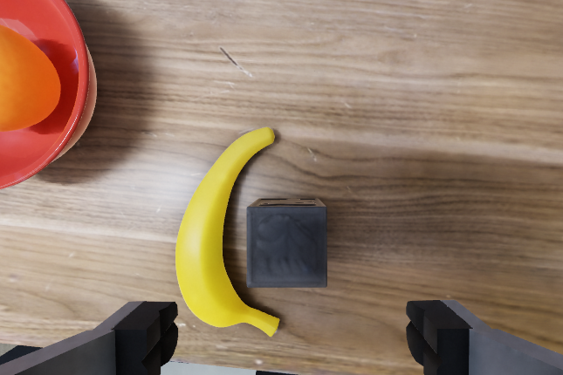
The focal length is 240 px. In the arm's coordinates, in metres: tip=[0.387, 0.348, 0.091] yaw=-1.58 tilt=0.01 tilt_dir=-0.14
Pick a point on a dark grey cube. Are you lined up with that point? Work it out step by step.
Dark grey cube: at (280, 262)
Going straight down, the gripper lands at: (292, 247)
Error right in the picture ≈ -0.008 m
Error up in the picture ≈ -0.010 m
Picture right, in the arm's axes = (cos(yaw), sin(yaw)) = (cos(-1.58), sin(-1.58)) = (-0.009, -1.000)
Picture up, in the arm's axes = (-sin(yaw), cos(yaw)) = (1.000, -0.009)
Move = error right × picture right + error up × picture up = -0.008 × (-0.009, -1.000) + (-0.010) × (1.000, -0.009) = (-0.010, 0.008) m
New position = tip + move = (0.387, 0.348) + (-0.010, 0.008) = (0.377, 0.356) m
Length of the move = √((-0.010)² + 0.008²) = 0.013 m
Lined up (within 0.02 m)? 0.013 < 0.02, so yes
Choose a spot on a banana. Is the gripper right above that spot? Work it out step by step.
Banana: at (198, 279)
Going straight down, the gripper lands at: (292, 247)
Error right in the picture ≈ -0.072 m
Error up in the picture ≈ -0.030 m
Picture right, in the arm's axes = (cos(yaw), sin(yaw)) = (cos(-1.58), sin(-1.58)) = (-0.009, -1.000)
Picture up, in the arm's axes = (-sin(yaw), cos(yaw)) = (1.000, -0.009)
Move = error right × picture right + error up × picture up = -0.072 × (-0.009, -1.000) + (-0.030) × (1.000, -0.009) = (-0.029, 0.072) m
New position = tip + move = (0.387, 0.348) + (-0.029, 0.072) = (0.358, 0.420) m
Length of the move = √((-0.029)² + 0.072²) = 0.078 m
Lined up (within 0.02 m)? 0.078 ≥ 0.02, so no
